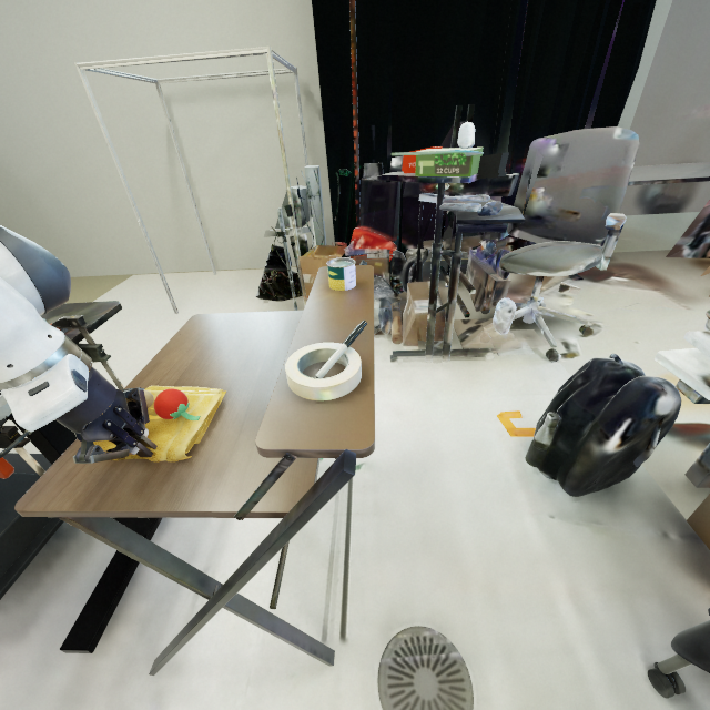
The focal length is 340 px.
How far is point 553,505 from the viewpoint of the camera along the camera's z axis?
1.194m

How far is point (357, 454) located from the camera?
398mm

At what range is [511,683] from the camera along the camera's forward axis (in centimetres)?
82.7

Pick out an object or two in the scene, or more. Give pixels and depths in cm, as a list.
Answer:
- corn can (346, 269): 75.1 cm
- white tape roll (318, 351): 53.2 cm
- red tomato plush (165, 404): 58.0 cm

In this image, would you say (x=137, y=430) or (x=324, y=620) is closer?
(x=137, y=430)

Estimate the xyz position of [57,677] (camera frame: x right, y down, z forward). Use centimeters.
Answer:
(-78.0, 84.4, 88.8)

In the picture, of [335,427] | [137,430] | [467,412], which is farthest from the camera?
[467,412]

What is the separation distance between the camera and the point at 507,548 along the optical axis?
108.4 centimetres

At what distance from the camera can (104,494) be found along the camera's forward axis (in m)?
0.513

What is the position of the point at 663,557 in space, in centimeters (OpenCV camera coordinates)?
(94.5, 62.0, 103.7)

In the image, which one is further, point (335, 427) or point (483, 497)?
point (483, 497)

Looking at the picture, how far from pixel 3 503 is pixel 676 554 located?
2.056 meters

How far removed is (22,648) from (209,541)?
50.9 centimetres

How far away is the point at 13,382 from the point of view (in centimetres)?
37.8

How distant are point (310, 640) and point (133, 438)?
2.222ft

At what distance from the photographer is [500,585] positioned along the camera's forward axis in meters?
1.001

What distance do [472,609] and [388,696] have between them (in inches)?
11.91

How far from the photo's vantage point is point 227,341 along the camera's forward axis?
87.4 centimetres
